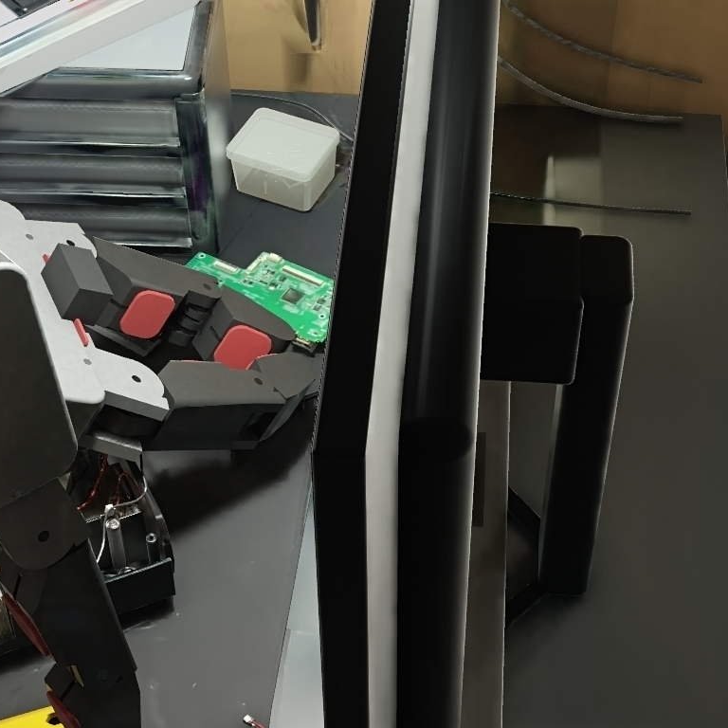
- how wide is the small translucent box @ column 300, row 166, more than 5.1 cm?
- Yes.
- When you look at this picture and think about how far things are from the camera, which would you say is nearer, the black monitor @ column 402, row 457 or the cable @ column 569, row 101?
- The black monitor.
